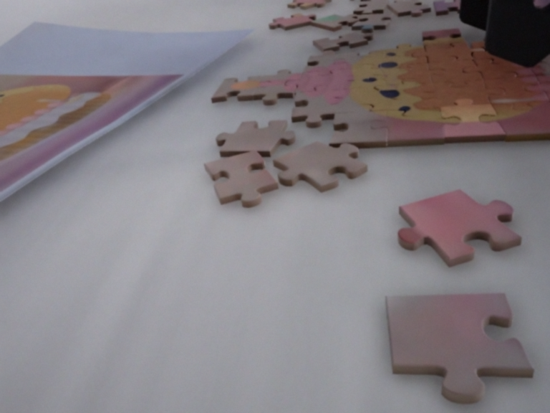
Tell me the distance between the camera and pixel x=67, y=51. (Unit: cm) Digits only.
27.2

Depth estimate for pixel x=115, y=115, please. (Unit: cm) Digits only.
18.4

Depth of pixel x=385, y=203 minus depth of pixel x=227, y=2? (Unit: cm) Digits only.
-22.2

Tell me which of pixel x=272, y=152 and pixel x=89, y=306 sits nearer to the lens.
pixel x=89, y=306

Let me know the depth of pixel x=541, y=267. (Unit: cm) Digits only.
9.6

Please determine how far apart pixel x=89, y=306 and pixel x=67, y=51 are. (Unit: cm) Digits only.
20.9

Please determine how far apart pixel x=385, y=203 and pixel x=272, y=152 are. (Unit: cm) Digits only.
4.1

